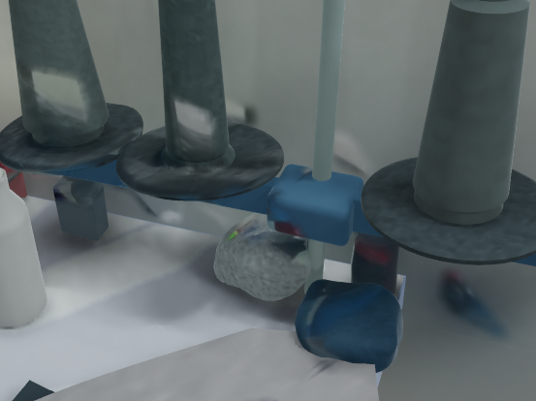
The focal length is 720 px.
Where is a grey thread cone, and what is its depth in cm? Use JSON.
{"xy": [51, 104], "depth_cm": 62.8}
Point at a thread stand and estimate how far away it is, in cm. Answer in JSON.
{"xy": [349, 200], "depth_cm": 57.2}
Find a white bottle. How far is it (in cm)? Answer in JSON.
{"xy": [4, 301], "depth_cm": 63.8}
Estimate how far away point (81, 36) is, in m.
0.621
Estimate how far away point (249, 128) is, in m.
0.660
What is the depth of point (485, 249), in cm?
49.3
